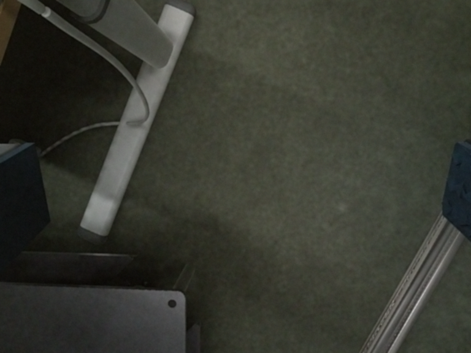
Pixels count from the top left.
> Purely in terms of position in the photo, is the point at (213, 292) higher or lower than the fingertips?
Lower
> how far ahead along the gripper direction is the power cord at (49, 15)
Roughly 21.5 cm
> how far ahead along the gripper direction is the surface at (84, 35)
Roughly 27.9 cm
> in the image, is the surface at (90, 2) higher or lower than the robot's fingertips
Higher
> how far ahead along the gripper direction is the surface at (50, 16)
Roughly 21.7 cm
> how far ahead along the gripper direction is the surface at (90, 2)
Roughly 38.3 cm
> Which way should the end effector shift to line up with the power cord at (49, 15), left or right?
Left
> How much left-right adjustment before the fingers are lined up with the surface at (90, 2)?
Left 16.2 cm
